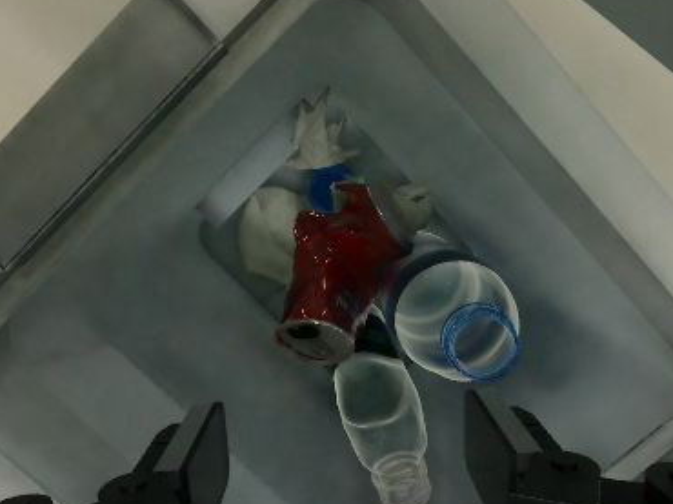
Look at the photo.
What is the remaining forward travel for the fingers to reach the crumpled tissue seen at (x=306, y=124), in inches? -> approx. 9.4 in
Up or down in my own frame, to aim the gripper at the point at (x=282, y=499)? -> down
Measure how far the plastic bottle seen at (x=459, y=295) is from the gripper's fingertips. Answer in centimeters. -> approx. 16.4 cm
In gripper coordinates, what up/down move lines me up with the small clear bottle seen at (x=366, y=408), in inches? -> 3.2 in down
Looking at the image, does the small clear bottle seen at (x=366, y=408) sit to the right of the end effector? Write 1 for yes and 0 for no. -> 1
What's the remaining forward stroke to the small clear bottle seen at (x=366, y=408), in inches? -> approx. 8.1 in
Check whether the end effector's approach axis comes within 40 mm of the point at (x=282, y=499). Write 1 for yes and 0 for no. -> 0
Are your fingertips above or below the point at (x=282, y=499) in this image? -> above
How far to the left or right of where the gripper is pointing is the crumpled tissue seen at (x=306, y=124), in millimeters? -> 17 mm to the left
